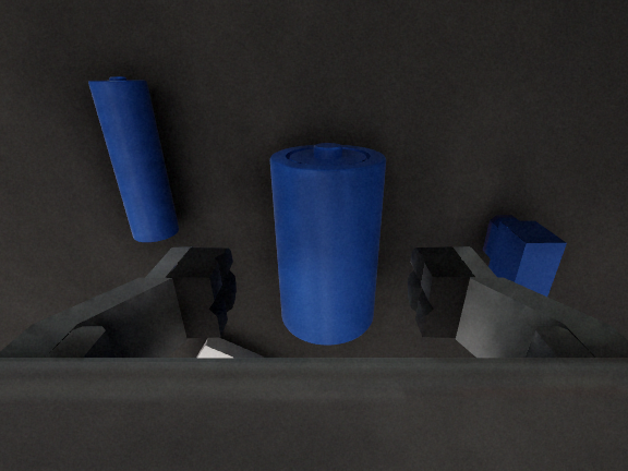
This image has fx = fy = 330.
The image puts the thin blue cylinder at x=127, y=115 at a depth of 9.5 cm.
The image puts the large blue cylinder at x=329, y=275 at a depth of 9.3 cm.
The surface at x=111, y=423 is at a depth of 3.3 cm.
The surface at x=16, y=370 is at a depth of 4.0 cm.
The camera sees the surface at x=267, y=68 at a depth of 10.3 cm.
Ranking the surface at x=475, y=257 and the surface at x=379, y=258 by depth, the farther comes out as the surface at x=379, y=258.
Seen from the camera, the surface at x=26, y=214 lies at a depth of 12.8 cm.
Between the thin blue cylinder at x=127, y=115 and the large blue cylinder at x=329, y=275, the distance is 7.4 cm.
